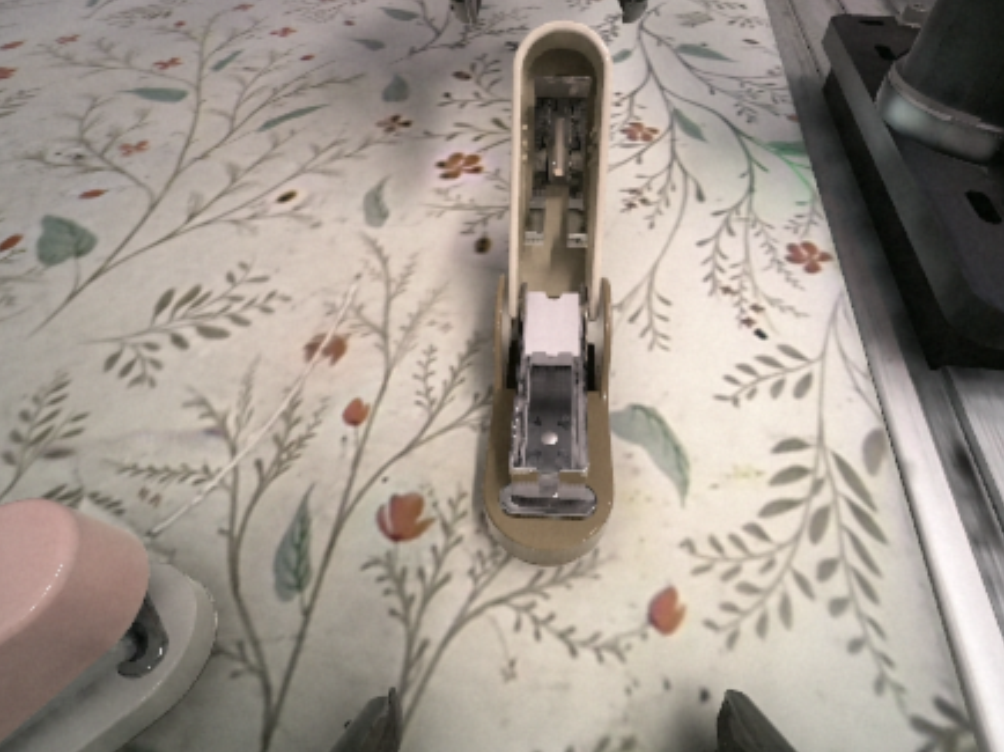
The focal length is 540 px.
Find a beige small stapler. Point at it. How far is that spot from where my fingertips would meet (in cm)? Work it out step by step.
Where the fingertips would meet: at (556, 733), depth: about 8.6 cm
Beige small stapler: at (551, 373), depth: about 12.4 cm
Ahead = object depth - fingertip depth = 12.4 - 8.6 = 3.8 cm
Right of the fingertips: about 0.0 cm
Down from the fingertips: about -5.7 cm
Distance = sqrt(ahead^2 + right^2 + down^2) = sqrt(3.8^2 + 0.0^2 + (-5.7)^2) = 6.9 cm
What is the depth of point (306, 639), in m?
0.102
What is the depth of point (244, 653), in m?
0.100
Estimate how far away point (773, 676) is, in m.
0.098
